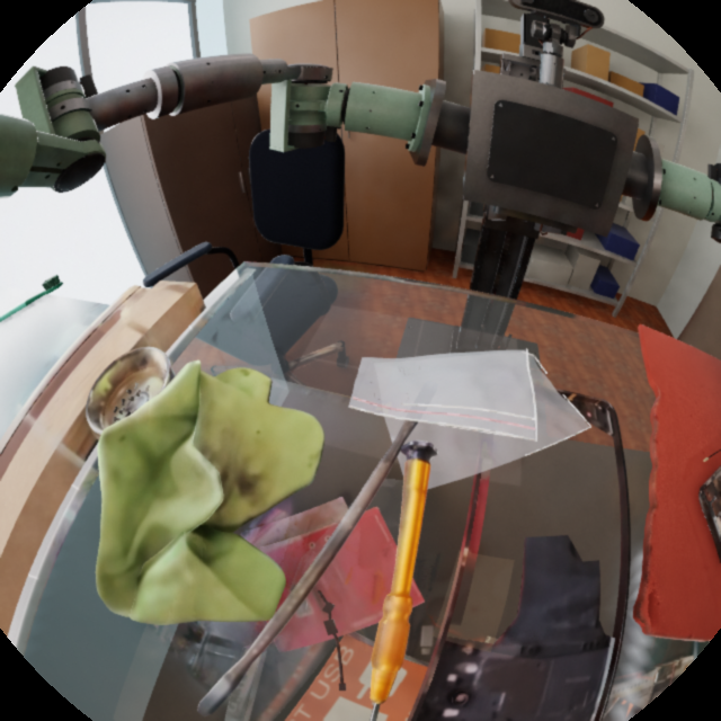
Input: the depth at the translucent plastic zip bag at (523,418)? (Unit: cm) No need to be exact. Reply in plain English.
Output: Depth: 11 cm.
Input: Depth to the orange screwdriver at (420,457), please. (Unit: cm) No need to be exact. Reply in plain English.
Output: I'd say 11 cm.
Input: Please compare the green cloth at (186,503) and the surface at (581,158) and say which is nearer to the camera. Reply in plain English.
Output: The closer one is the green cloth at (186,503).
Input: How far is the surface at (222,245) from where the picture was taken? (Unit: cm) No need to be exact. Reply in plain English.
Output: The surface at (222,245) sits about 162 cm away.
Input: Guess how far the green toothbrush at (47,284) is from the lens. (Unit: cm) No need to be exact. Reply in plain English.
Output: Looks like 20 cm.
Input: Please identify which of the metal spudger at (312,575) and the red work mat at (677,429) is nearest the camera. Reply in plain English.
Output: Looks like the metal spudger.
Input: Of the surface at (443,664) and the surface at (135,294), which one is farther from the camera? Reply in plain English.
Output: The surface at (135,294) is farther.
Input: is the surface at (703,434) behind the surface at (126,550) depth-wise
Yes or no?
Output: yes
